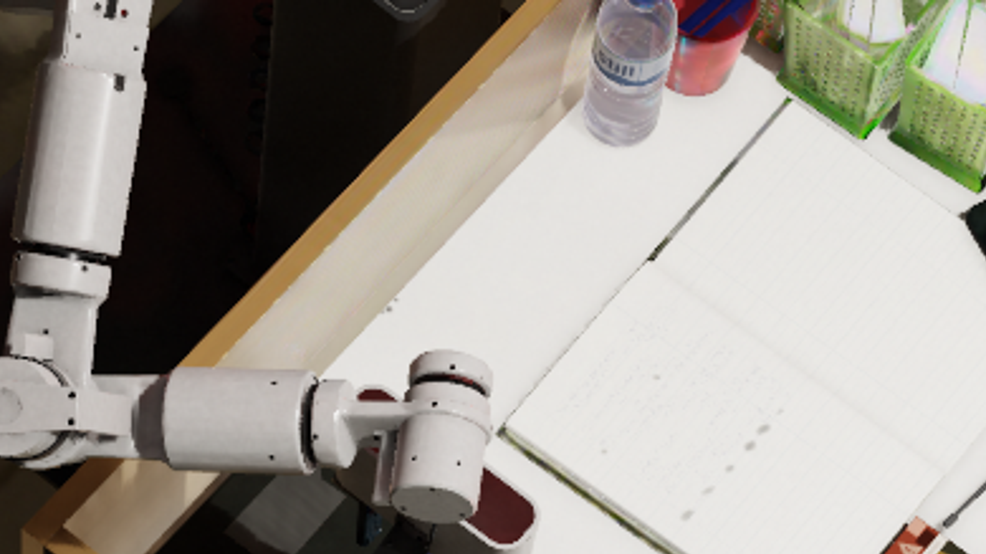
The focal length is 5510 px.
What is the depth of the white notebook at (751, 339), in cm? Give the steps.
True span: about 29.4 cm
Edge pixels: (649, 255), (932, 488)
Span in pixels = sqrt((932 - 649)^2 + (488 - 255)^2) = 367 px
Distance from the camera = focal length * true span / span in pixels = 5510 * 29.4 / 367 = 441.4 cm
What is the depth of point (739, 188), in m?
4.376
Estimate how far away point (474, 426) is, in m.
3.713
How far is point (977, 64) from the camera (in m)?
4.319
